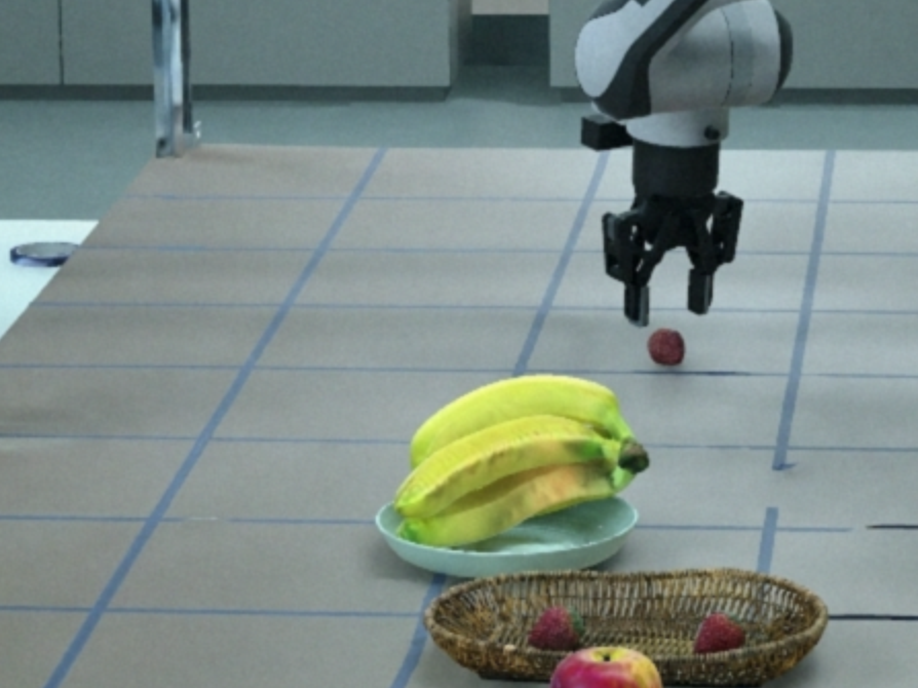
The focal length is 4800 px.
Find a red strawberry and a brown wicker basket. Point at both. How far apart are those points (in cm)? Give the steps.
Red strawberry: at (561, 633), depth ≈ 334.8 cm
Brown wicker basket: at (760, 647), depth ≈ 326.0 cm
Difference across the image ≈ 13.4 cm
Depth difference = 334.8 − 326.0 = 8.8 cm
Total distance = √(difference across the image² + depth difference²) = √(13.4² + 8.8²) = 16.0 cm
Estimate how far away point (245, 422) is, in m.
4.029
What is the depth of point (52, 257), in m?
4.980
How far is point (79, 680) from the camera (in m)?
3.341
